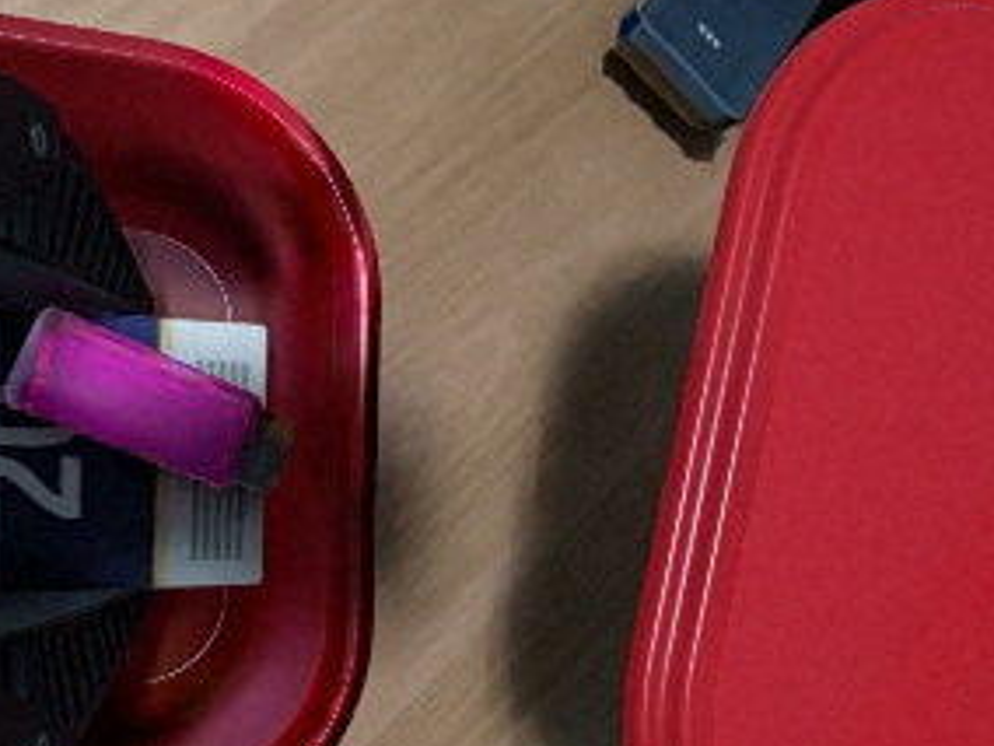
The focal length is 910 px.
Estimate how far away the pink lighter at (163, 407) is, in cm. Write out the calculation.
True size ≈ 5.5 cm
Opposite edges: (21, 351), (286, 456)
Apparent size = √((286 - 21)² + (456 - 351)²) = 285 px
Depth = focal length × true size / apparent size = 910 × 5.5 / 285 = 17.6 cm
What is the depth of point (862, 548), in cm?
13.2
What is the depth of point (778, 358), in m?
0.13
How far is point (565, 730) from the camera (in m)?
0.27
